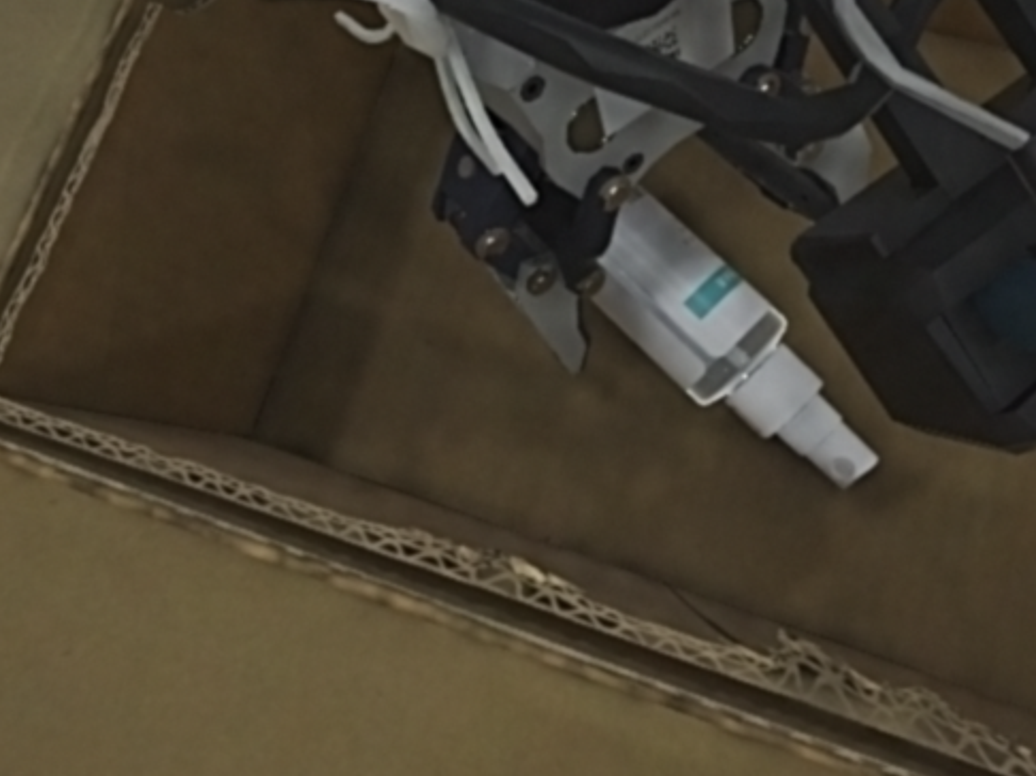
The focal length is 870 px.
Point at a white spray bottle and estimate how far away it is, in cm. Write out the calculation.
Location: (659, 263)
Opposite edges: (690, 394), (771, 306)
Size in pixels = √((771 - 690)² + (394 - 306)²) = 120 px
Physical size ≈ 3.8 cm
Distance from the camera = focal length × physical size / size in pixels = 870 × 3.8 / 120 = 27.6 cm
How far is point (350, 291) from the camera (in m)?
0.33
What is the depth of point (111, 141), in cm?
18.6
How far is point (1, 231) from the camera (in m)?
0.17
